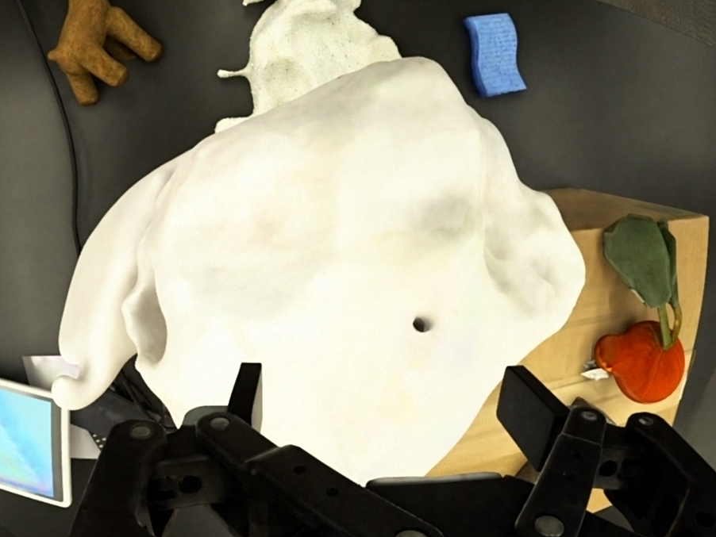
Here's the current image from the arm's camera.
Q1. Distance, the brown plush animal near column 115, row 29 to the red orange toy near column 637, row 365, in cm?
A1. 64.5 cm.

Q2. Estimate how far from the lens the black cable near column 48, row 74 is. I need it in cm.
A2. 45.5 cm.

Q3. From the viewpoint of this shot, is the red orange toy near column 637, row 365 under 30 cm away?
A3. No.

Q4. From this vantage point, how far off is the blue sponge near column 493, row 35, in cm?
A4. 54.8 cm.

Q5. Guess how far the brown plush animal near column 115, row 29 is from the lens. I need it in cm.
A5. 43.8 cm.

Q6. For this image, determine the depth of the spot at pixel column 485, row 301. I need it in cm.
A6. 27.2 cm.

Q7. Please compute the straight-line distance between the black cable near column 48, row 74 and the blue sponge near column 493, row 35. I need it in cm.
A7. 57.3 cm.

Q8. I'm trying to figure out if the spot at pixel column 86, row 1 or the spot at pixel column 606, row 17 is closer to the camera. Which?
A8. The spot at pixel column 86, row 1.

